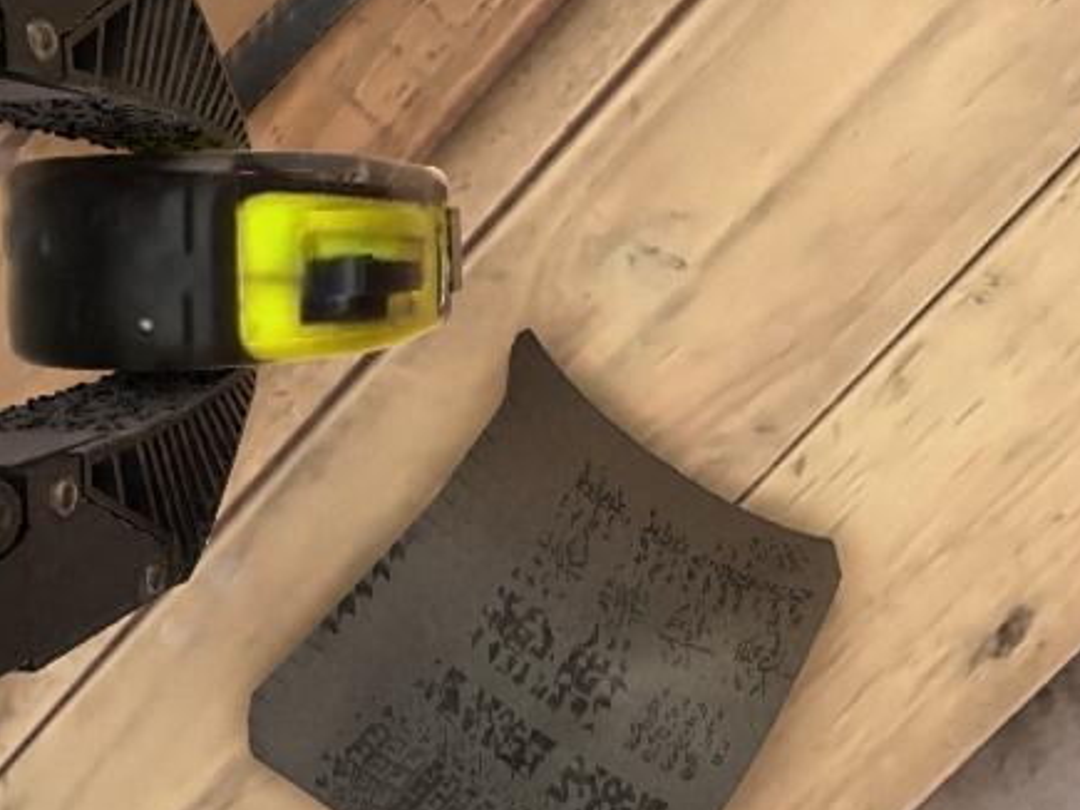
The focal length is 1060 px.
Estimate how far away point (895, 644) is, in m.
0.282
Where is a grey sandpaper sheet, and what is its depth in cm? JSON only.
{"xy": [641, 642], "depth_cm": 28.6}
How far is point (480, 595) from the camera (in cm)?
29.1
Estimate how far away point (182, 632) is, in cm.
30.3
